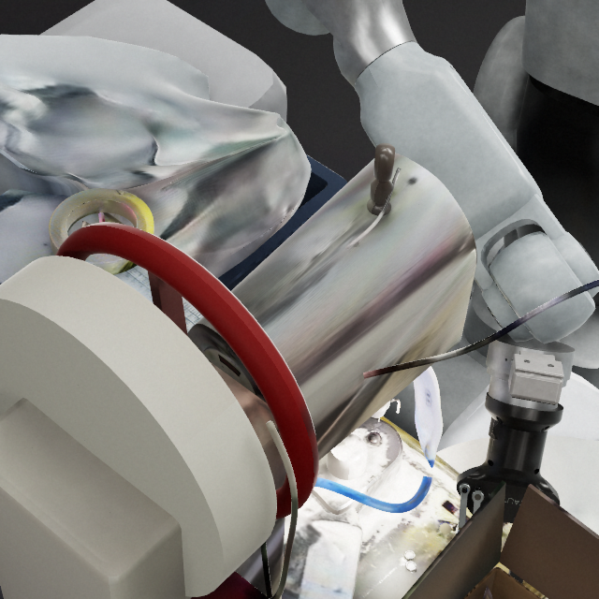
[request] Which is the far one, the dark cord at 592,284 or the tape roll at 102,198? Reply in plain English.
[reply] The tape roll, I'd say.
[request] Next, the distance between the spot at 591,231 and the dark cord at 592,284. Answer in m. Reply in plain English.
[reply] Roughly 0.75 meters in a straight line.
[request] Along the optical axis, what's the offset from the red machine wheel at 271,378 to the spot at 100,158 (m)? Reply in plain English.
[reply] The spot at 100,158 is 0.66 meters farther back.
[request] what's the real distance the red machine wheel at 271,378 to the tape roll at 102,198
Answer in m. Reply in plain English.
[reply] About 0.72 meters, straight-line.
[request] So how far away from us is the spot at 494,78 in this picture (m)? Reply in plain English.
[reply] Depth: 1.71 meters.
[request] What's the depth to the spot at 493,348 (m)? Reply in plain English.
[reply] The depth is 1.28 meters.
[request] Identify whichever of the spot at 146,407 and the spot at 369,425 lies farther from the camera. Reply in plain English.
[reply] The spot at 369,425 is more distant.
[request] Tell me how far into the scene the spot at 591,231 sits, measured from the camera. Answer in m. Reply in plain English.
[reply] I'd say 1.82 meters.
